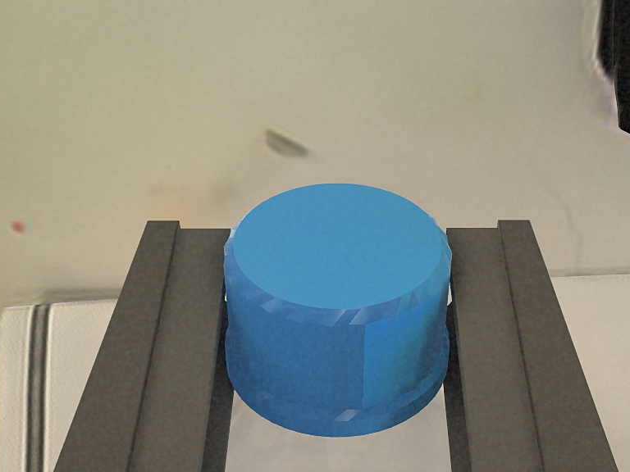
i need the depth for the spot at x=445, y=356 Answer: Its depth is about 13.6cm.
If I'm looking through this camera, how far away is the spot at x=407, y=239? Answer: Somewhere near 12.9cm.
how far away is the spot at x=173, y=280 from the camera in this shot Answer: Around 13.1cm.
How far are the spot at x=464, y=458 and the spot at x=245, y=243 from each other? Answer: Approximately 4.1cm.
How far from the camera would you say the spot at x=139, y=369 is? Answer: It's roughly 11.8cm from the lens.
